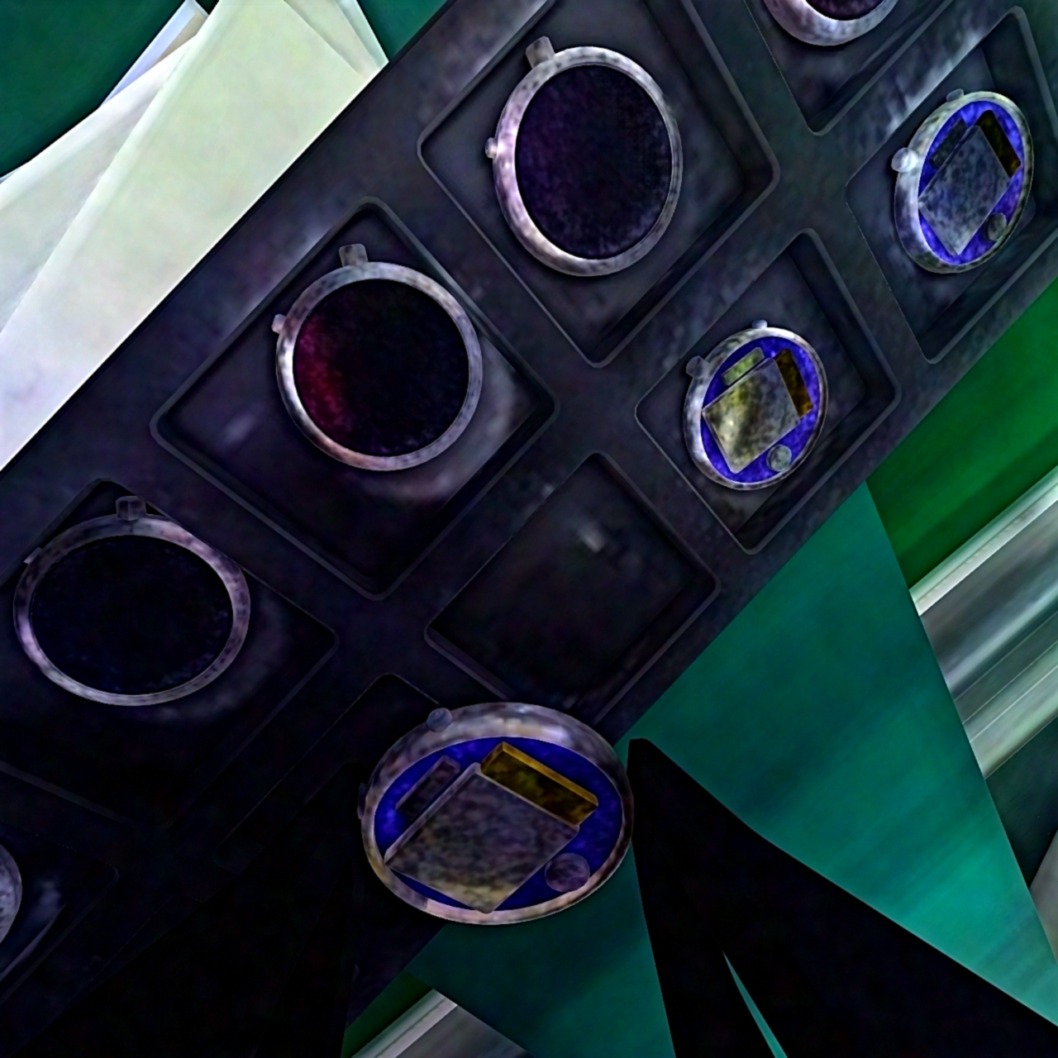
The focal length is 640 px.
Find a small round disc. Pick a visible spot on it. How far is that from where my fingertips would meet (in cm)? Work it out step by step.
Where the fingertips would meet: at (497, 780), depth: about 11.1 cm
Small round disc: at (535, 822), depth: about 10.3 cm
Ahead = object depth - fingertip depth = 10.3 - 11.1 = -0.8 cm
Right of the fingertips: about 0.6 cm
Down from the fingertips: about 0.4 cm
Straight-line distance = sqrt(ahead^2 + right^2 + down^2) = sqrt((-0.8)^2 + 0.6^2 + 0.4^2) = 1.1 cm
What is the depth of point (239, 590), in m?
0.147
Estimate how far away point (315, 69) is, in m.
0.243
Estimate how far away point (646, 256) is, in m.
0.162
